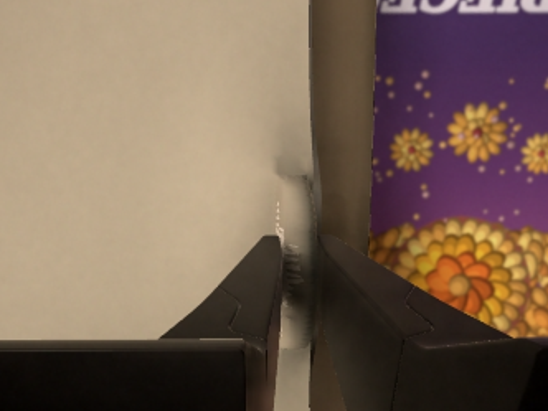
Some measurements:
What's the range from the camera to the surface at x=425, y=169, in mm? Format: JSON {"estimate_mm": 152}
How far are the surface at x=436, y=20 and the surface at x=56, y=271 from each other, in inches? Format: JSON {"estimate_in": 6.0}
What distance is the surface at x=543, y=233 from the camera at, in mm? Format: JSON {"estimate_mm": 155}
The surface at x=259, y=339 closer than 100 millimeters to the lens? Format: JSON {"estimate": true}
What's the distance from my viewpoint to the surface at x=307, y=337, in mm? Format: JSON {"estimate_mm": 106}
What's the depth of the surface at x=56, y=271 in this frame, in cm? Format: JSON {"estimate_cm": 13.5}
